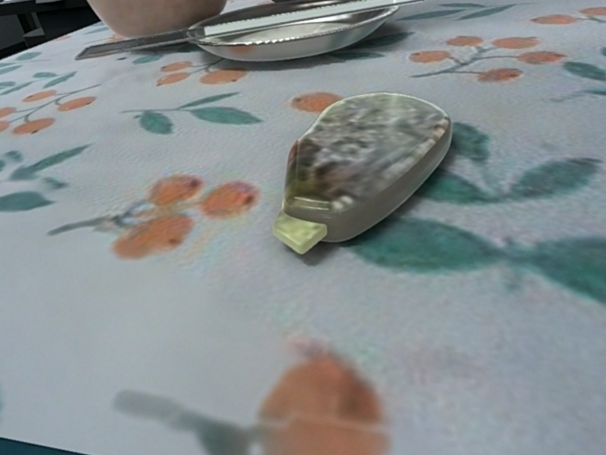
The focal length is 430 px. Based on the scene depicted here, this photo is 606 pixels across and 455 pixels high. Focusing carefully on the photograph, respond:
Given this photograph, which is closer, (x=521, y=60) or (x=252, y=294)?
(x=252, y=294)

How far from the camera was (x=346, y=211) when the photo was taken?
102 mm

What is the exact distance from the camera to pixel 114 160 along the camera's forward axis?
0.163m

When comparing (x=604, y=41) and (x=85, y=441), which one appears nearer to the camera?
(x=85, y=441)

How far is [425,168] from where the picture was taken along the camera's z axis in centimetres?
12.1

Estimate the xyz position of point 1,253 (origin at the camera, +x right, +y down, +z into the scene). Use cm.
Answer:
(-8.7, 0.8, 11.8)

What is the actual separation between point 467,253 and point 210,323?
6.0 centimetres

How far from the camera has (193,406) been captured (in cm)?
7.5

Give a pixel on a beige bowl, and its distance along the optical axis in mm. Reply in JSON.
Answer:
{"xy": [145, 5], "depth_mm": 280}

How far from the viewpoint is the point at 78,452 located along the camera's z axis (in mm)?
69

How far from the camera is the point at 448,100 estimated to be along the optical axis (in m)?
0.177

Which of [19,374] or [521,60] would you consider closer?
[19,374]

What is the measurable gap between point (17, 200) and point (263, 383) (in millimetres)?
120

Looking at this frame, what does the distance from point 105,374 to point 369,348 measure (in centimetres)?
5.1

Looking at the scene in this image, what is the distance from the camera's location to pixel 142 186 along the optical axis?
0.470 ft

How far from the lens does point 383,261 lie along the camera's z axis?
0.333ft

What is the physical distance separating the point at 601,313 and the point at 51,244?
0.438 feet

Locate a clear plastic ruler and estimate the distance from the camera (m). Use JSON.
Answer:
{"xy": [153, 42], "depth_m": 0.250}

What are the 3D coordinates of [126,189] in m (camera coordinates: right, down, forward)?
(-0.060, -0.013, 0.142)
